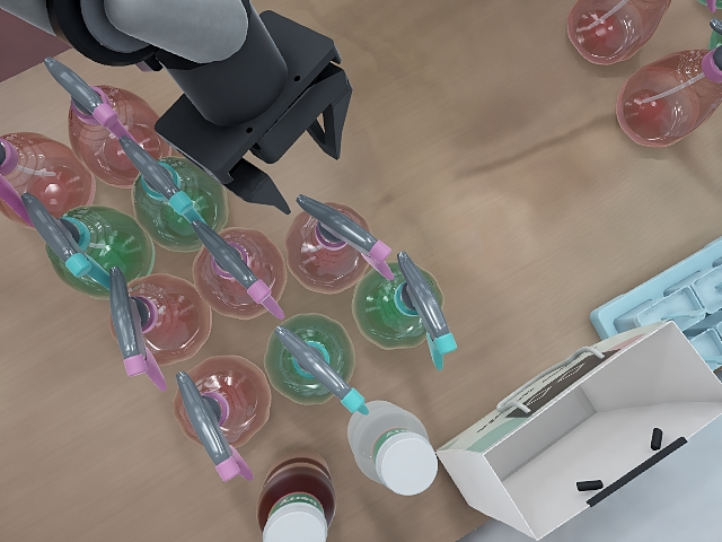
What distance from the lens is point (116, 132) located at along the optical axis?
514 millimetres

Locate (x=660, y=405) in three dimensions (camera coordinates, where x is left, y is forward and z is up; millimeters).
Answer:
(-247, 535, -111)

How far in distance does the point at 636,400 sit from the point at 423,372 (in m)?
0.204

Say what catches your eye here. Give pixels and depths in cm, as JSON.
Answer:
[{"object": "pink spray bottle", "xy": [661, 113], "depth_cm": 64.9}, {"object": "light blue popsicle mold", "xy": [712, 252], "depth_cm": 69.2}, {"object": "white paper gift bag", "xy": [640, 387], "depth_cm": 55.7}]

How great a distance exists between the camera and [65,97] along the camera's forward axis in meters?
0.673

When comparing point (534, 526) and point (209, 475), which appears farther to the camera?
point (209, 475)

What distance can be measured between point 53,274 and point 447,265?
40.2cm

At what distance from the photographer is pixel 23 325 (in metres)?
0.643

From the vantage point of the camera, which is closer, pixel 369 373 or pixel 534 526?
pixel 534 526

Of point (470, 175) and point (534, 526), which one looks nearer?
point (534, 526)

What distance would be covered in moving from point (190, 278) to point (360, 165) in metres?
0.213

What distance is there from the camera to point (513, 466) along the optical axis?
0.666m

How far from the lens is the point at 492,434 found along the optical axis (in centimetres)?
47.0

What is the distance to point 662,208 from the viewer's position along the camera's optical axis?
71.6cm

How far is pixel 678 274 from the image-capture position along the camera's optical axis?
2.249 ft

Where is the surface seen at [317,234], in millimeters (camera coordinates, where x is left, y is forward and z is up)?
(36, 541, 31)

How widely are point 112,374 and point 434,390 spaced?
32.6 centimetres

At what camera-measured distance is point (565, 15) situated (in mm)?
733
